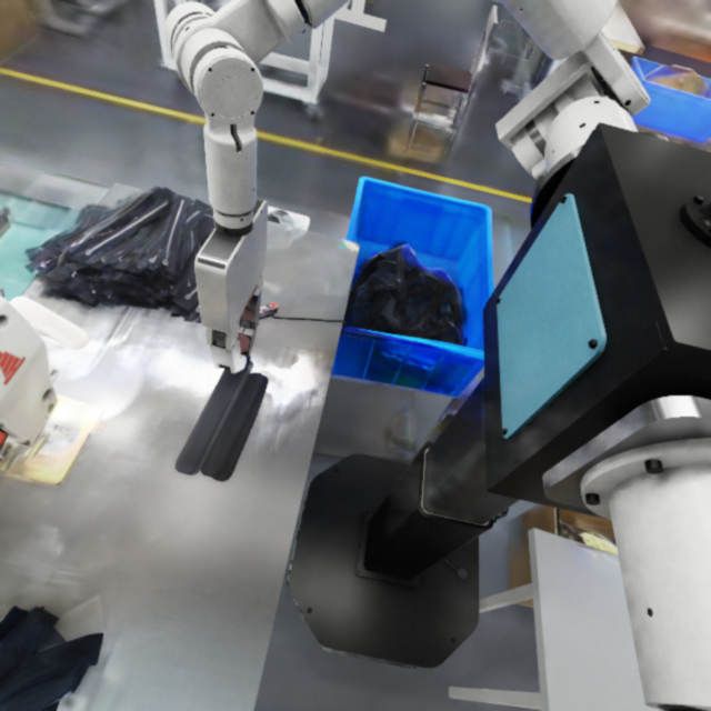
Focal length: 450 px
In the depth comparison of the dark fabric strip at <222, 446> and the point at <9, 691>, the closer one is the point at <9, 691>.
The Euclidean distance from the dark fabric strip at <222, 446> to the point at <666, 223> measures twenty-four inches.
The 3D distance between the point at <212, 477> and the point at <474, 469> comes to fifteen inches.
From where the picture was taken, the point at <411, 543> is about thirty-seven inches away.
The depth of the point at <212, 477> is twenty-six inches.
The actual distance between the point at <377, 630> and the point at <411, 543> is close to fourteen inches.
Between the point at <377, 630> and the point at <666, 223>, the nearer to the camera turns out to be the point at <666, 223>.
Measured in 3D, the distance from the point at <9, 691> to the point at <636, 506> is twenty-five inches.
